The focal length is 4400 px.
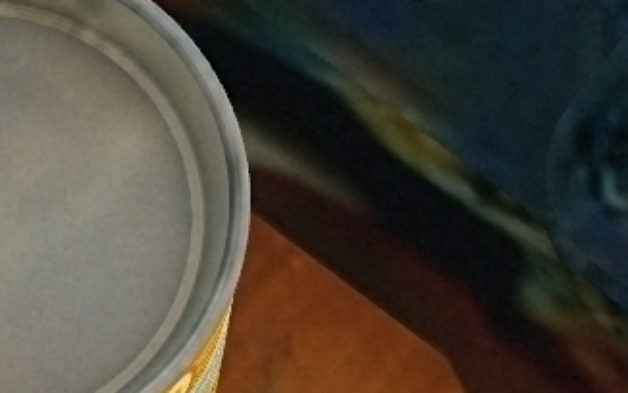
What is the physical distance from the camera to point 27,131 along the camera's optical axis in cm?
53.9

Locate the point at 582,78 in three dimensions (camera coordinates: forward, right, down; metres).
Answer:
(0.553, 0.034, -0.015)

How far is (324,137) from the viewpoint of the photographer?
553 mm

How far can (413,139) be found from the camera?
0.55m

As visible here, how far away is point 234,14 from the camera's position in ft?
1.81

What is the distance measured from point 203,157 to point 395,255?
0.04 metres

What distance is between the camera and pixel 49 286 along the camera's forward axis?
53.3 centimetres

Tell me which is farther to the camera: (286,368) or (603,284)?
(286,368)

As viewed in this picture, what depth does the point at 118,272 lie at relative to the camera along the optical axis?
0.53 m

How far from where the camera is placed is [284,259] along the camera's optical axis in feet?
1.93

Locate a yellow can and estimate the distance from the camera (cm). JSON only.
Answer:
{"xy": [41, 293], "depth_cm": 53.3}

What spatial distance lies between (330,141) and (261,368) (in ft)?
0.14

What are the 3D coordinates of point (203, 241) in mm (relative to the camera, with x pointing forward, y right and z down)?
(536, -13, 6)

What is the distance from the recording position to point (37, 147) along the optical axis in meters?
0.54

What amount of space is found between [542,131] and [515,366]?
31 mm
